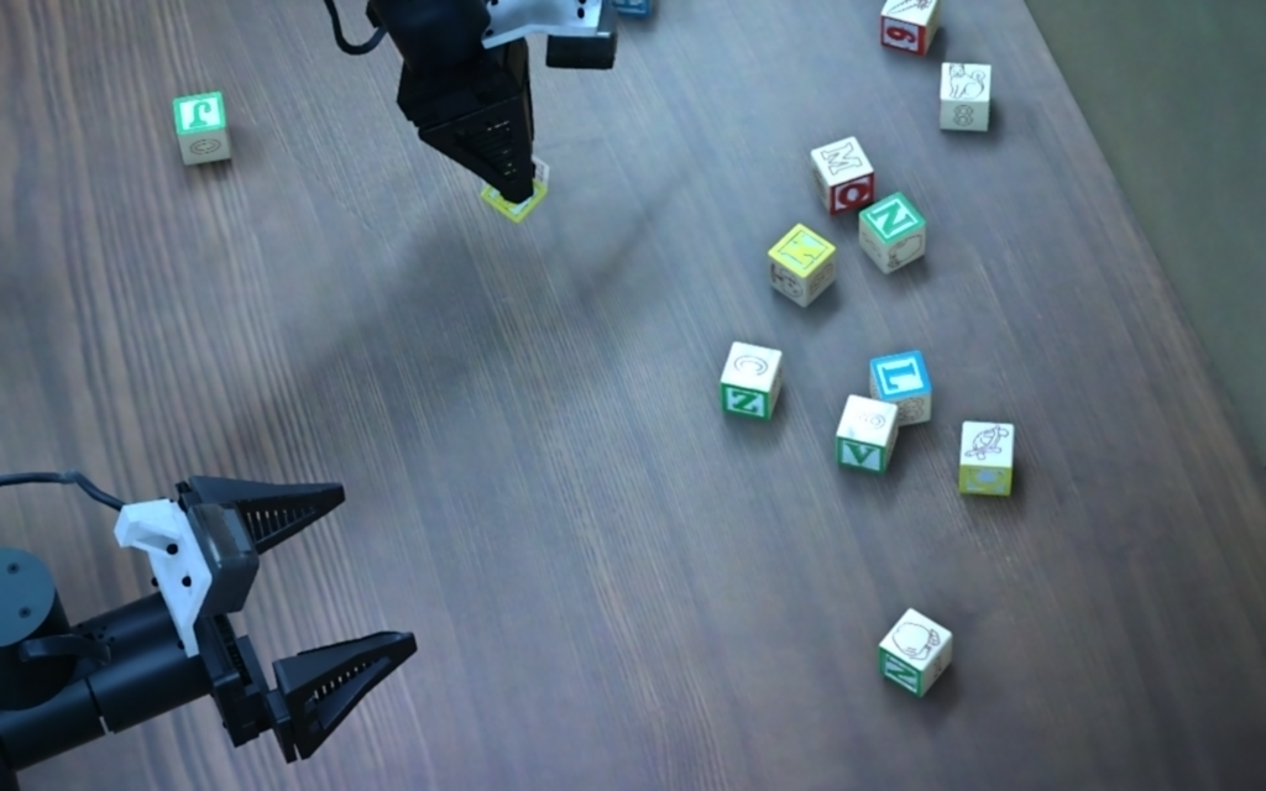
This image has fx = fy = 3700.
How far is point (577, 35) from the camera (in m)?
2.137
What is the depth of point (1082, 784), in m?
2.020
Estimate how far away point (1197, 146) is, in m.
2.093
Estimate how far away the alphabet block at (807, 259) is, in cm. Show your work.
True size ≈ 4.3 cm
Opposite edges: (777, 289), (826, 241)
Size in pixels = √((826 − 777)² + (289 − 241)²) = 69 px
Depth = focal length × true size ÷ size in pixels = 3700 × 4.3 ÷ 69 = 230.6 cm
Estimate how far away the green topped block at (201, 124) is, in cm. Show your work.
True size ≈ 4.2 cm
Opposite edges: (197, 95), (208, 161)
Size in pixels = √((208 − 197)² + (161 − 95)²) = 67 px
Depth = focal length × true size ÷ size in pixels = 3700 × 4.2 ÷ 67 = 231.9 cm
